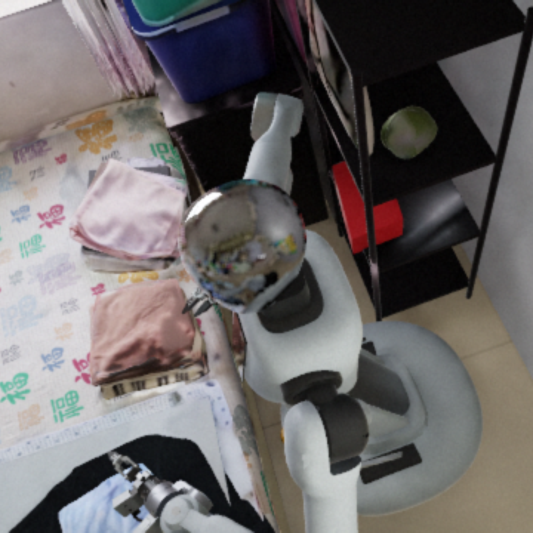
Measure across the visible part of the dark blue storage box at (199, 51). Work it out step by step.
True span ≈ 34.6 cm
Endpoints: (151, 51), (273, 51)
Span in pixels = 273 - 151 = 122 px
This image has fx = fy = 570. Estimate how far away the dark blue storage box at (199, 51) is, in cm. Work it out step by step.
Depth = focal length · true span / span in pixels = 570 · 34.6 / 122 = 161.7 cm
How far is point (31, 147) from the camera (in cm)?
218.3
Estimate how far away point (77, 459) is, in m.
1.571
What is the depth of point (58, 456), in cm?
158.3
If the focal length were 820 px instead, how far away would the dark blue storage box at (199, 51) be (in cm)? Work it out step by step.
Depth = focal length · true span / span in pixels = 820 · 34.6 / 122 = 232.6 cm
